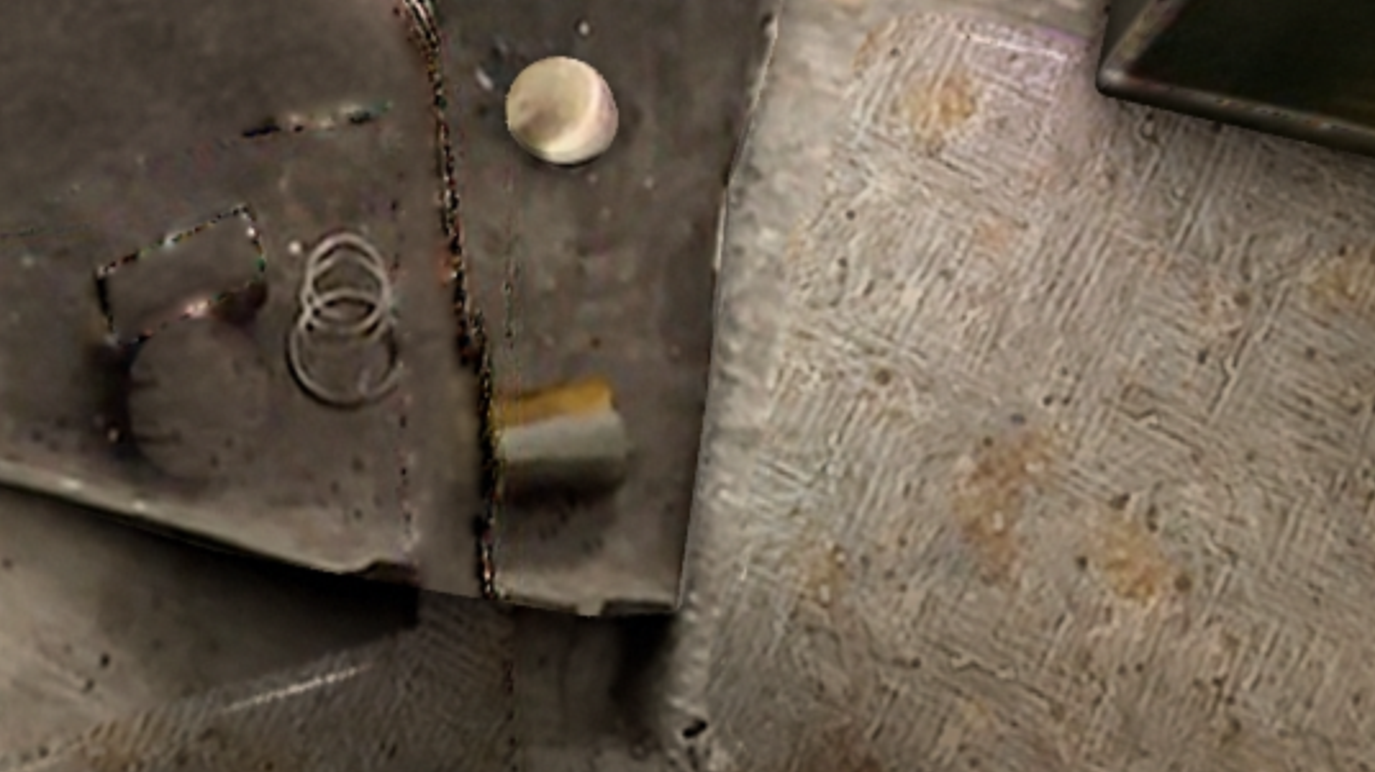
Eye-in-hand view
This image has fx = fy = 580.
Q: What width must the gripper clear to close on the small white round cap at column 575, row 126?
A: 4.0 cm
